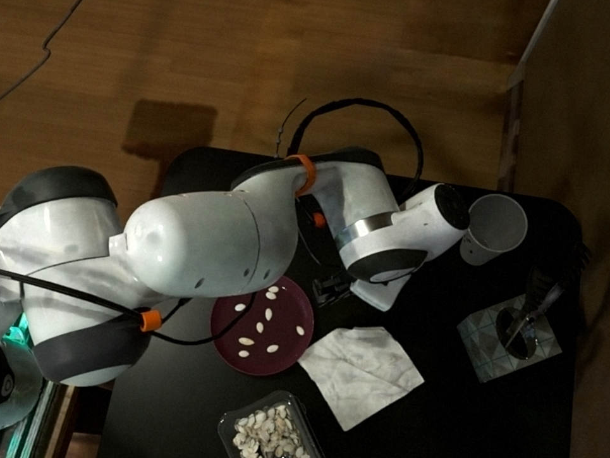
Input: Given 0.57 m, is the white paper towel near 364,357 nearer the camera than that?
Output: No.
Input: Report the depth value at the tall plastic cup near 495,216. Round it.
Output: 1.3 m.
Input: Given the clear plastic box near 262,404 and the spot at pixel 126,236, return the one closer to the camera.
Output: The spot at pixel 126,236.
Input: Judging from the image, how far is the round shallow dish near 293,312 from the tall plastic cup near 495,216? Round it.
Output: 0.4 m.
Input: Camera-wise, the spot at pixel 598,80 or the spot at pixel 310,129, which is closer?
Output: The spot at pixel 598,80.
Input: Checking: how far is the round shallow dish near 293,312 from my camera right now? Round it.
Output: 1.3 m.
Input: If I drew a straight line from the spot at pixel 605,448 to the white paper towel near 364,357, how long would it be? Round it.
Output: 0.4 m.
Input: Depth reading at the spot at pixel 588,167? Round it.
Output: 1.4 m.
